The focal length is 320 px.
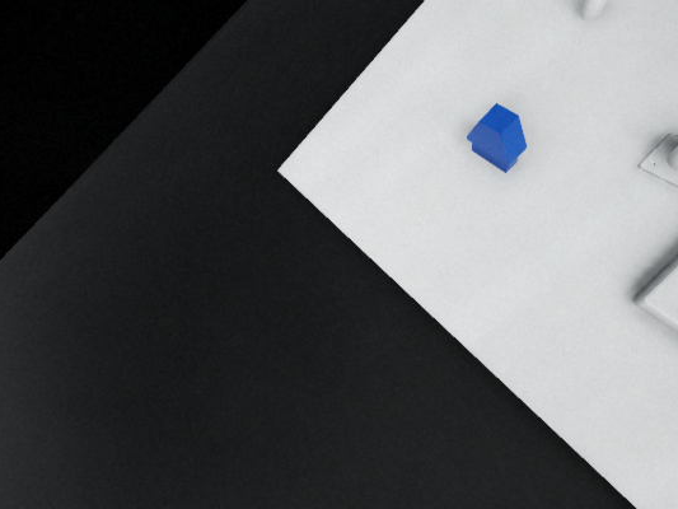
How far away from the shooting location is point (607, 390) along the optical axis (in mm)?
106

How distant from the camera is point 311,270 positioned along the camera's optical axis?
0.547 feet

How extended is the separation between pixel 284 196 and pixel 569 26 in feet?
0.51

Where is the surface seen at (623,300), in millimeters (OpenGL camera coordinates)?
(99, -16, -110)

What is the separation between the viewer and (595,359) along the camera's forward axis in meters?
0.11

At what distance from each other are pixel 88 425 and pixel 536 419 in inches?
9.75

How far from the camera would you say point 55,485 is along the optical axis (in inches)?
7.81

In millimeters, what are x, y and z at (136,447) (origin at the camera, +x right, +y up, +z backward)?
(-115, -110, -182)

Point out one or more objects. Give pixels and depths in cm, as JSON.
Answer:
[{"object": "small blue block", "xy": [486, 138], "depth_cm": 12.2}]

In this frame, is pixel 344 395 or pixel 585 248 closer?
pixel 585 248

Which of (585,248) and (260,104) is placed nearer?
(585,248)

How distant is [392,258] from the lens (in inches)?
5.72

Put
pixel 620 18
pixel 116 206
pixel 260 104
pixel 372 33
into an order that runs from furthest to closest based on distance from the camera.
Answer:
pixel 116 206
pixel 260 104
pixel 372 33
pixel 620 18

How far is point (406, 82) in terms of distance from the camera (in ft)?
0.54

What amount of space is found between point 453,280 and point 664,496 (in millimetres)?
89

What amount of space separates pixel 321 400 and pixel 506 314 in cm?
9.0

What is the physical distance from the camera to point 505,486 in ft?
0.38

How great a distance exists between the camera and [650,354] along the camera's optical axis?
0.10 metres
